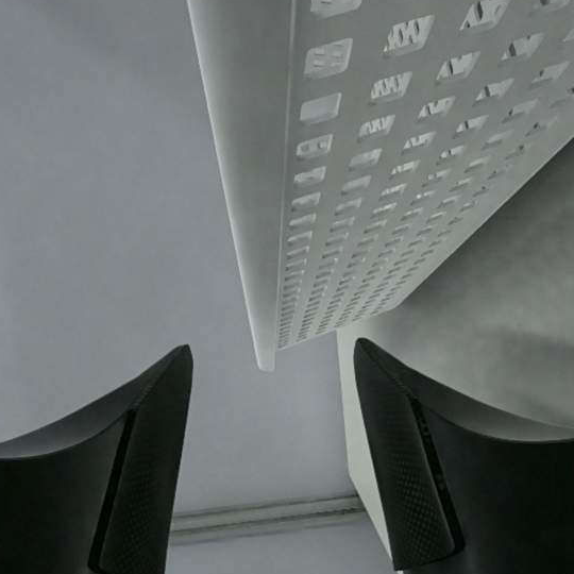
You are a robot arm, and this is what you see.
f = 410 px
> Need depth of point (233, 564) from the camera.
19.4 inches.
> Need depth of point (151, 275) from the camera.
21.9 inches.
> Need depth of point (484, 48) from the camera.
3.1 inches.
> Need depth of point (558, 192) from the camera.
5.9 inches.
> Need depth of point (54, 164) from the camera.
21.5 inches.
